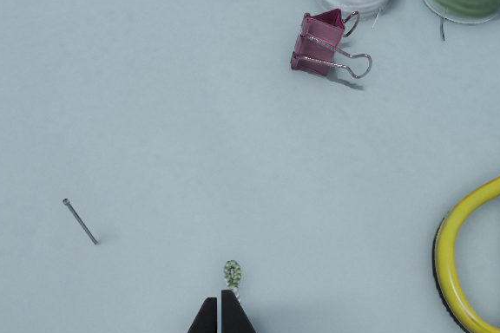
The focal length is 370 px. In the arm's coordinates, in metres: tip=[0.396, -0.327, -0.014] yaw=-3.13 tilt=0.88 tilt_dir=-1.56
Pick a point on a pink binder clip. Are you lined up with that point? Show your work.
Pink binder clip: pixel (321, 52)
Going straight down, the gripper lands at: (220, 323)
Offset right in the picture ~ 0.055 m
Offset up in the picture ~ 0.136 m
Picture right, in the arm's axes = (cos(yaw), sin(yaw)) = (cos(-3.13), sin(-3.13)) = (-1.000, -0.012)
Picture up, in the arm's axes = (-sin(yaw), cos(yaw)) = (0.012, -1.000)
Move = offset right * picture right + offset up * picture up = 0.055 * (-1.000, -0.012) + 0.136 * (0.012, -1.000) = (-0.053, -0.137) m
Target = tip + move = (0.396, -0.327) + (-0.053, -0.137) = (0.343, -0.464) m
Distance to move = sqrt((-0.053)**2 + (-0.137)**2) = 0.147 m
Lined up (within 0.02 m)? 0.147 >= 0.02, so no
